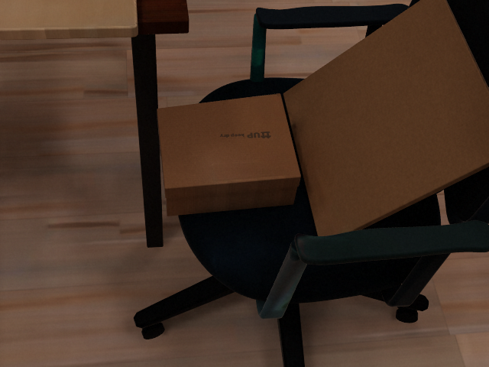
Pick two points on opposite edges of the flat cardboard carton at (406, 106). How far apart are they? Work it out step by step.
Real size ≈ 35.1 cm
Opposite edges: (299, 160), (480, 70)
Size in pixels = √((480 − 299)² + (160 − 70)²) = 202 px
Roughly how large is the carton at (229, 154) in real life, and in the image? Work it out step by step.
Real size ≈ 22.5 cm
Opposite edges: (161, 161), (294, 148)
Size in pixels = √((294 − 161)² + (161 − 148)²) = 134 px
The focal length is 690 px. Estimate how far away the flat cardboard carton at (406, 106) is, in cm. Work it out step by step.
Depth = focal length × real size ÷ size in pixels = 690 × 35.1 ÷ 202 = 119.9 cm
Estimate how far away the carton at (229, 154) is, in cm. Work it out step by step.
Depth = focal length × real size ÷ size in pixels = 690 × 22.5 ÷ 134 = 115.9 cm
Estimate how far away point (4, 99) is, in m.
1.923
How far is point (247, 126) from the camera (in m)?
1.198
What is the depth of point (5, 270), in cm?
161.5
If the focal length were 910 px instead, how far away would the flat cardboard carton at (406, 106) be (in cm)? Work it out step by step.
Depth = focal length × real size ÷ size in pixels = 910 × 35.1 ÷ 202 = 158.1 cm
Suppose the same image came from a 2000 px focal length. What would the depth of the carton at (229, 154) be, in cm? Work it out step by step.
Depth = focal length × real size ÷ size in pixels = 2000 × 22.5 ÷ 134 = 335.8 cm
